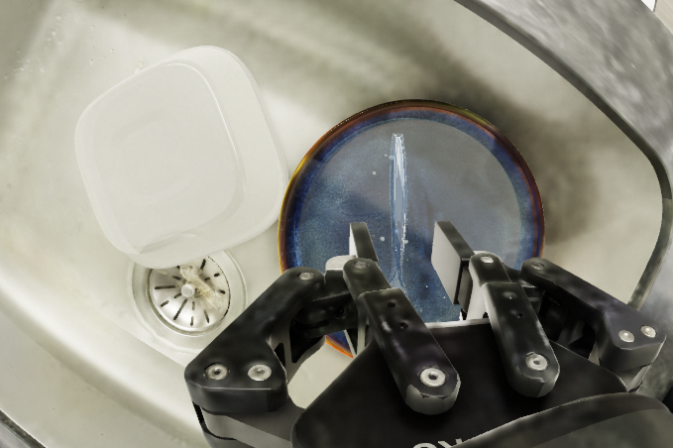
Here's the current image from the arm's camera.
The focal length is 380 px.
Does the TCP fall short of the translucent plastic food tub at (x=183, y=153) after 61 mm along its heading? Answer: Yes
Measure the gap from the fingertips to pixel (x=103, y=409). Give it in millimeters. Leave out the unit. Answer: 308
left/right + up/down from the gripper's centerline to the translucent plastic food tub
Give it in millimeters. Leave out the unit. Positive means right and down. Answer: -134, -20
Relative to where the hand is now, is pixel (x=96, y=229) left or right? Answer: left
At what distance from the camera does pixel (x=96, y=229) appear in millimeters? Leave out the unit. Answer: 329
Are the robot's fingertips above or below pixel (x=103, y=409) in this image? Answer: Above
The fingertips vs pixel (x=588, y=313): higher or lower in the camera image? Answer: Higher
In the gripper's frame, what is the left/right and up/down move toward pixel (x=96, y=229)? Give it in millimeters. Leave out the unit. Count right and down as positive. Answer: -250, 58
